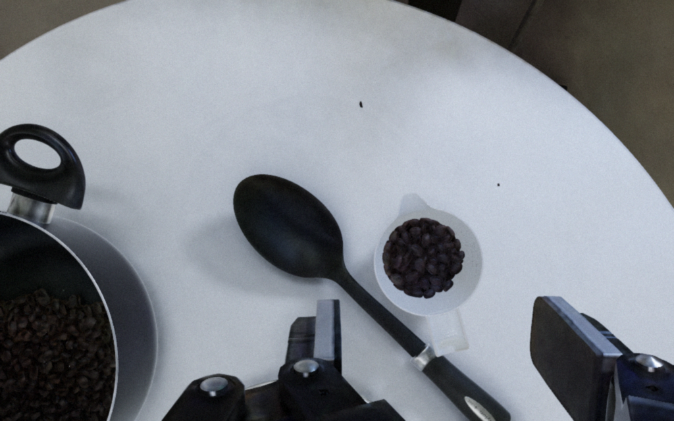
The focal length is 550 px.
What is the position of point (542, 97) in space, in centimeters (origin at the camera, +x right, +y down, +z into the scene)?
(18.5, -10.1, 49.3)

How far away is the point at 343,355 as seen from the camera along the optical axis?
501 millimetres

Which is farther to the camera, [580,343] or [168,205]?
[168,205]

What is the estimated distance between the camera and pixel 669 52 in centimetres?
118.7

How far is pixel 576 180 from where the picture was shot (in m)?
0.488

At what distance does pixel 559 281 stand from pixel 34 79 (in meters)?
0.533

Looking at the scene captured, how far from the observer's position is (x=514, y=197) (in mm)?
492

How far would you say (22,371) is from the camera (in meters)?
0.516

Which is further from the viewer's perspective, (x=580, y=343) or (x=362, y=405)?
(x=580, y=343)

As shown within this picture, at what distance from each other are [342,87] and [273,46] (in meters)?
0.077

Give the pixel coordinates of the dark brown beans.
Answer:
[23,373]

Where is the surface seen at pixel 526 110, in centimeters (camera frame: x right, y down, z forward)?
(17.0, -9.0, 49.4)

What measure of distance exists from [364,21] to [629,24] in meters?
0.949

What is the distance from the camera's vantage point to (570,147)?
48.9cm

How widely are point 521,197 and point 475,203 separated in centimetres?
4.1

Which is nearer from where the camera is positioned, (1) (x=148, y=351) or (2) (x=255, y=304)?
(1) (x=148, y=351)

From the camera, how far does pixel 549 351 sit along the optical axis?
0.148 metres

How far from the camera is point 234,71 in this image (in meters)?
0.520

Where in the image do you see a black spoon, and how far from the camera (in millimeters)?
(297, 220), 503 millimeters
